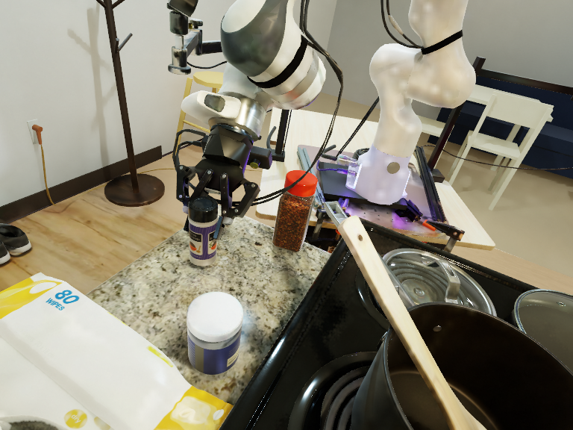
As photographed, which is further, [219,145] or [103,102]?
[103,102]

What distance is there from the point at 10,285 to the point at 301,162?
1.39 m

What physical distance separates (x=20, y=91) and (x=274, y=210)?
1.52 meters

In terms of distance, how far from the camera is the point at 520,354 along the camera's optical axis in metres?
0.32

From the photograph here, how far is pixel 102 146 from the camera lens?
2122mm

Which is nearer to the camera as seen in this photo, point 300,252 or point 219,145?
point 219,145

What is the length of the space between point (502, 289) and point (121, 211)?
198.3 cm

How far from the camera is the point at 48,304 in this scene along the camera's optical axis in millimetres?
401

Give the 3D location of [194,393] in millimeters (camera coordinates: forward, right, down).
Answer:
(354, -97, 187)

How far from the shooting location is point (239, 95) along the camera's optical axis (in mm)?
528

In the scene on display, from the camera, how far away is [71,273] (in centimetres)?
157.4

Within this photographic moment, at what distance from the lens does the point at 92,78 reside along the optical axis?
6.207ft

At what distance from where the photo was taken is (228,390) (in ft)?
1.33

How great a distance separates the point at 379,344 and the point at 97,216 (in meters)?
2.00

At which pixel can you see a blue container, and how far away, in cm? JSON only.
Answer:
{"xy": [224, 360], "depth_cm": 40.6}

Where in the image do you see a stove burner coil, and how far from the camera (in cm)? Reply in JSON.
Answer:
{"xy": [327, 417], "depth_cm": 33.4}

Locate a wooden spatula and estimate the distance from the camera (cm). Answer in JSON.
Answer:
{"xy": [433, 381], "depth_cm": 28.8}

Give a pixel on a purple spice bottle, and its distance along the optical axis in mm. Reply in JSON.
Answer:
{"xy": [206, 251], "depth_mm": 538}

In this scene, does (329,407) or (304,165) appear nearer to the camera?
(329,407)

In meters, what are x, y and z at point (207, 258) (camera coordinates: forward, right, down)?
(0.549, -0.128, 0.071)

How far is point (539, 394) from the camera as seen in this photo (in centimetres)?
31.0
